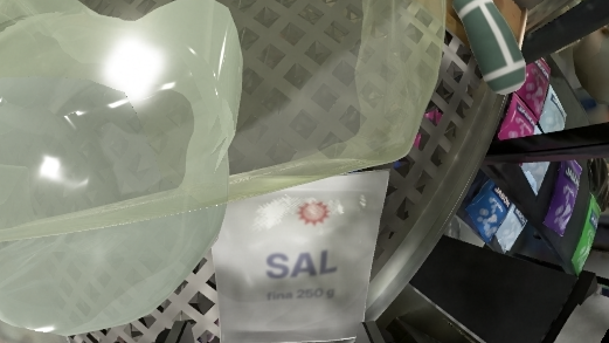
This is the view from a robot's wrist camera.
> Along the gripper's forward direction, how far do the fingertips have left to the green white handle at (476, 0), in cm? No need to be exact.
2 centimetres
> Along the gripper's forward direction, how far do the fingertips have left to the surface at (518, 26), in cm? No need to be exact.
6 centimetres
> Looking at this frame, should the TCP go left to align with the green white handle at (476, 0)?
No
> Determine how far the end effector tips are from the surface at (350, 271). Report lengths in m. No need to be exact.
0.05 metres
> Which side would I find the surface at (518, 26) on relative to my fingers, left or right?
Right
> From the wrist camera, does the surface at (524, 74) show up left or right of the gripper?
Right
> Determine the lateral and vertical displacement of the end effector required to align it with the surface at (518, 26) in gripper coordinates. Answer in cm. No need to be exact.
Right 23 centimetres and up 21 centimetres
